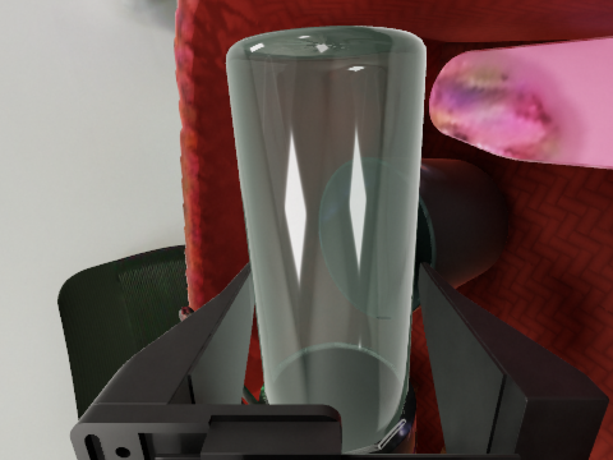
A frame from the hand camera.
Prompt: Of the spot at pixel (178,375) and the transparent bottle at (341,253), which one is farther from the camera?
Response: transparent bottle at (341,253)

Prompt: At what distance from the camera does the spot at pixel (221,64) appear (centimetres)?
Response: 18.9

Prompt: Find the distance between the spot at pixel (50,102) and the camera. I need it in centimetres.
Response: 107.7

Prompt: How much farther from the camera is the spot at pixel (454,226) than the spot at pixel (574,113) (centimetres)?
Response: 8.0

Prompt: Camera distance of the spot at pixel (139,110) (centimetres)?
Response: 120.1

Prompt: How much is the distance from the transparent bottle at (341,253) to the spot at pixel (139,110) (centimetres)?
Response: 129.3

